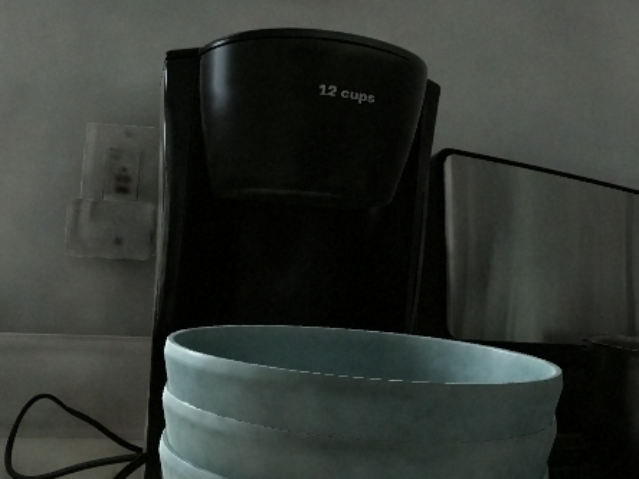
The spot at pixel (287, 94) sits 39.4 centimeters from the camera.
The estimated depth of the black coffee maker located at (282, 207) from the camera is 53.9 centimeters.
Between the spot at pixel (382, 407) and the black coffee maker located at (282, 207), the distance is 43.5 centimeters.
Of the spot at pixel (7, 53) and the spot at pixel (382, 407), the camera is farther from the spot at pixel (7, 53).
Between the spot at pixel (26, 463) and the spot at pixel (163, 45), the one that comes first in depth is the spot at pixel (26, 463).
